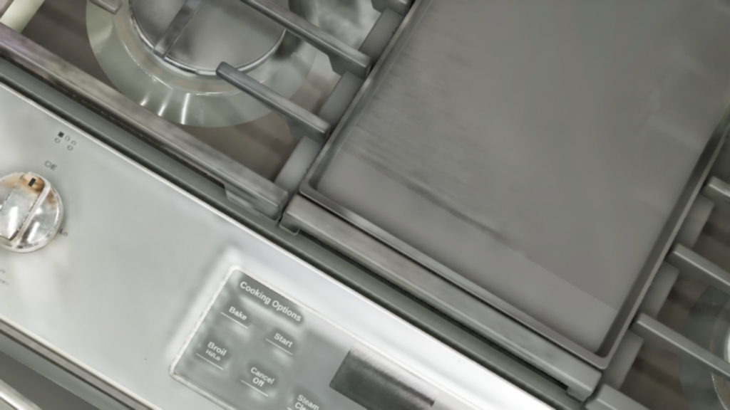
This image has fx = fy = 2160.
Distance of the stove grate seen at <341, 55> from the lens?

1.5m

Tell me the distance between the stove grate seen at <341, 55> and the surface at <713, 106>.

0.3m

So is the surface at <117, 85> further from the camera than 2m, would you say? Reply YES or NO.

NO

please estimate depth for the surface at <655, 43>

1.5m

Distance from the surface at <669, 313> to the surface at <531, 11>?

0.2m

